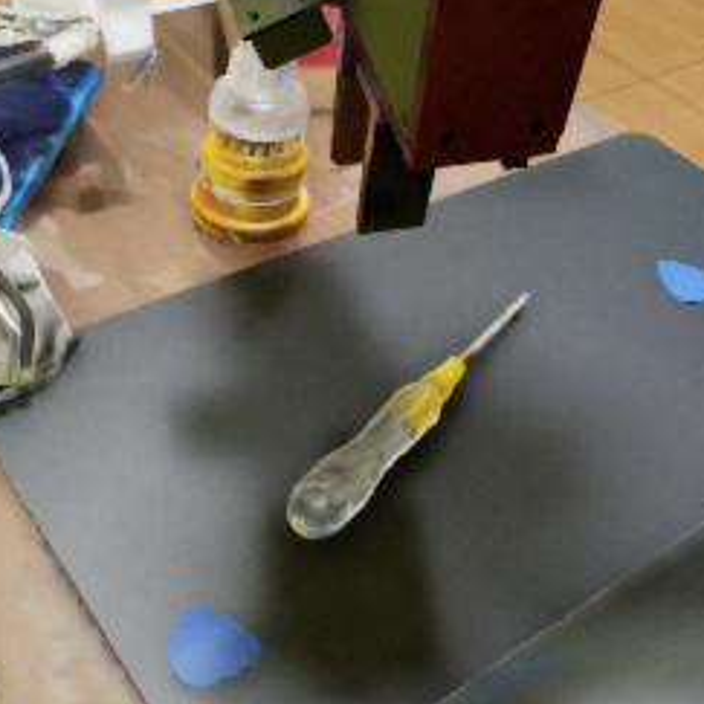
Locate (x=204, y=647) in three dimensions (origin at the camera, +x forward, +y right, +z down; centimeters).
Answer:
(35.8, -4.6, 9.1)

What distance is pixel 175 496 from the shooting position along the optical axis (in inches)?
15.73

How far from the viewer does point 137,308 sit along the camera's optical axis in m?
0.467

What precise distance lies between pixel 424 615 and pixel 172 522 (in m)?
0.091

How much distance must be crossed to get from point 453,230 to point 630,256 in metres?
0.086

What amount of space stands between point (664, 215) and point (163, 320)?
266mm

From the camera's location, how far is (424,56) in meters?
0.270

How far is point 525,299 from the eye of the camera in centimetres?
49.8

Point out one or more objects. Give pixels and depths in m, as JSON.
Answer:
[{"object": "clear bit set cover", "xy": [244, 102], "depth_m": 0.471}, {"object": "clear handled yellow screwdriver", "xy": [320, 508], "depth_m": 0.382}, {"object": "blue pry pick", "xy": [204, 638], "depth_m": 0.360}]

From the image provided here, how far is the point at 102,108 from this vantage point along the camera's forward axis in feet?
1.897

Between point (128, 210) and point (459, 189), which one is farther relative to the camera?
point (459, 189)

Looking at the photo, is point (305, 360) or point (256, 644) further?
point (305, 360)

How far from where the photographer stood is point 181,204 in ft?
1.730

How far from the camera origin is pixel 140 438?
0.416 meters

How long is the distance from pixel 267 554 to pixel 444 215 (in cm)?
22.0

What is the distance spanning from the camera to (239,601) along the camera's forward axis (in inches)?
14.69

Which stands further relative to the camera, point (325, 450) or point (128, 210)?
point (128, 210)

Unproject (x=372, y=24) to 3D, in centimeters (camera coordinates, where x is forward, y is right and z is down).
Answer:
(30.9, 0.6, -9.3)
